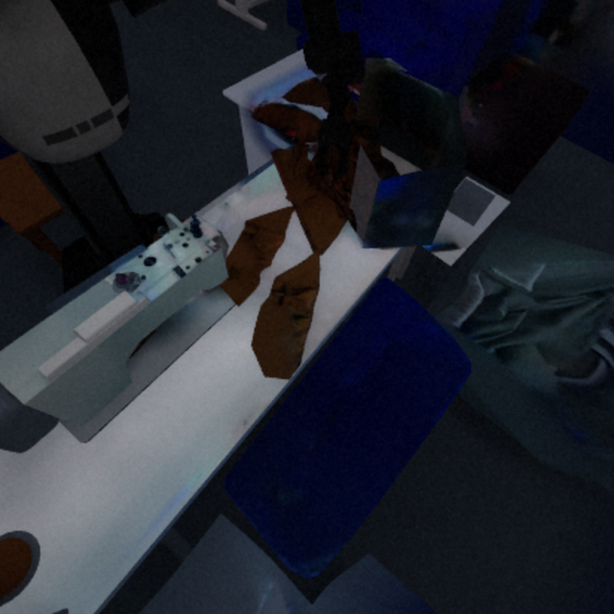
Where along the depth axis is the blue bin located at (382,347), counting from the camera (metres)?
Answer:
1.071
The spot at pixel (237,265) and the spot at pixel (473,311): which one is nearer to the camera?
Answer:
spot at pixel (237,265)
Range to the spot at pixel (52,204) (metres)?
Answer:
1.523
Give me the range from the camera to the folded board screen located at (439,149). Give it in metres.
Answer:
1.112
Is the spot at pixel (198,231) nearer the camera than the spot at pixel (208,323) is? (yes/no)
Answer:
Yes
